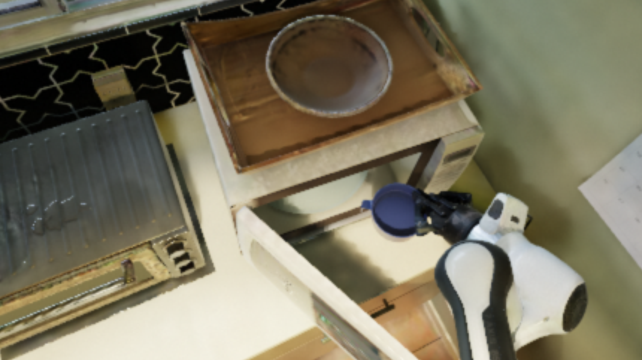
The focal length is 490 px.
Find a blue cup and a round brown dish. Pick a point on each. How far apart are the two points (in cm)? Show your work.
Blue cup: pixel (388, 211), depth ≈ 94.6 cm
Round brown dish: pixel (318, 70), depth ≈ 101.2 cm
Difference across the image ≈ 30.8 cm
Depth difference = 101.2 − 94.6 = 6.6 cm
Straight-line distance = √(difference across the image² + depth difference²) = √(30.8² + 6.6²) = 31.5 cm
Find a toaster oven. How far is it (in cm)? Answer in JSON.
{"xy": [96, 215], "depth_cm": 87.6}
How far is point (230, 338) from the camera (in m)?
1.02
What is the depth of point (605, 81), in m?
0.82
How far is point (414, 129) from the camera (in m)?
0.98
